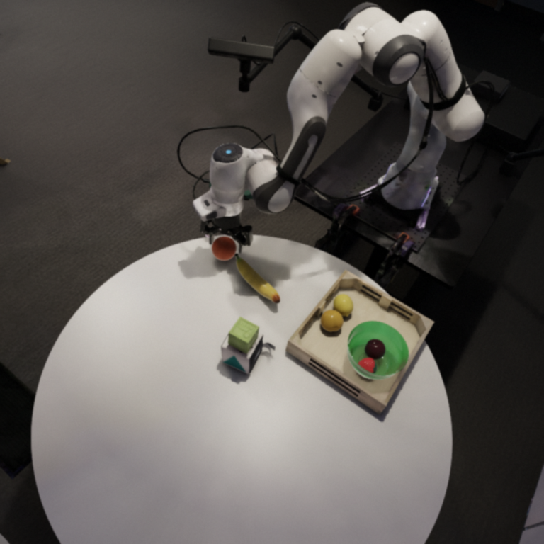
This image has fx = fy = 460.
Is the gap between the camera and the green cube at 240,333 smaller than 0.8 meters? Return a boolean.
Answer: False
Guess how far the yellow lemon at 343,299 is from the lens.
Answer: 1.25 meters.
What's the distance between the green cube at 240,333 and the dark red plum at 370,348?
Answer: 0.34 meters.
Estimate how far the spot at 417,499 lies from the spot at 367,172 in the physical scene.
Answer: 1.04 meters.
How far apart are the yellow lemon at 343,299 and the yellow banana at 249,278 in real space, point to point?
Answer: 0.27 meters.
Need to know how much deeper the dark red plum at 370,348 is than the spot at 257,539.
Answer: 0.24 meters.
